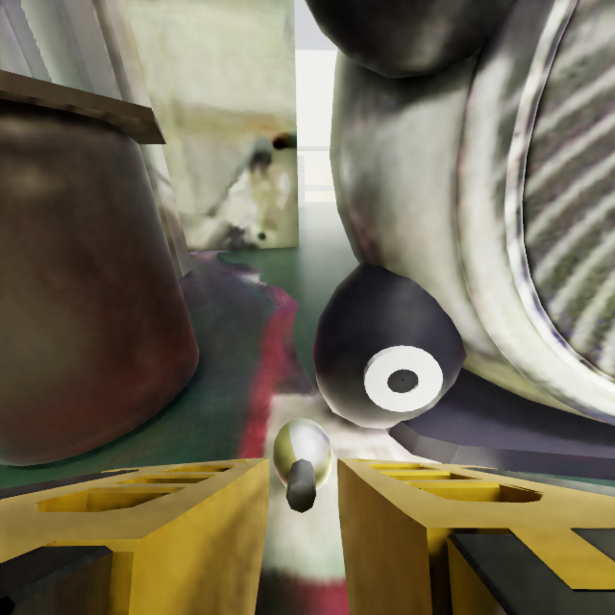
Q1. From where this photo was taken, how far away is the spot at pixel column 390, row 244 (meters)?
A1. 0.075

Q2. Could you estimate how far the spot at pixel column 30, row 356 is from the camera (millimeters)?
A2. 69

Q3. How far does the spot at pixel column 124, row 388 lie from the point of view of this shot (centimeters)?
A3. 8.9

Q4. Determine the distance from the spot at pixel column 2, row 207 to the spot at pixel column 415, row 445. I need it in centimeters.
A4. 14.1

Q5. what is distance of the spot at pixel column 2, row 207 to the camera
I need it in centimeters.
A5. 5.5

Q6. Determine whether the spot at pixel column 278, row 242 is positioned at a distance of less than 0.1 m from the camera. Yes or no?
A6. No

